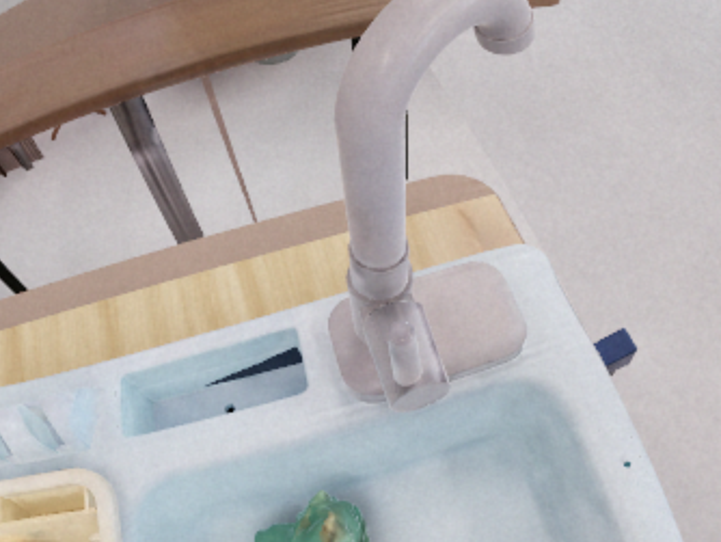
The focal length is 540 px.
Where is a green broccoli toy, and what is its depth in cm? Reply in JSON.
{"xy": [335, 530], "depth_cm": 21.5}
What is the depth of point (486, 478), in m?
0.260
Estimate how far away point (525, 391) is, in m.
0.239
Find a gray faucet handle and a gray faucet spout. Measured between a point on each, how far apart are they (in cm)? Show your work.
Gray faucet handle: at (400, 368), depth ≈ 17.0 cm
Gray faucet spout: at (428, 29), depth ≈ 12.4 cm
Offset across the image ≈ 9.2 cm
Depth offset = 17.0 − 12.4 = 4.6 cm
Total distance = √(offset across the image² + depth offset²) = √(9.2² + 4.6²) = 10.3 cm
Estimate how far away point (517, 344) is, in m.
0.231
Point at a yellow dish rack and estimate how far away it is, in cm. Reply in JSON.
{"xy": [11, 517], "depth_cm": 21.4}
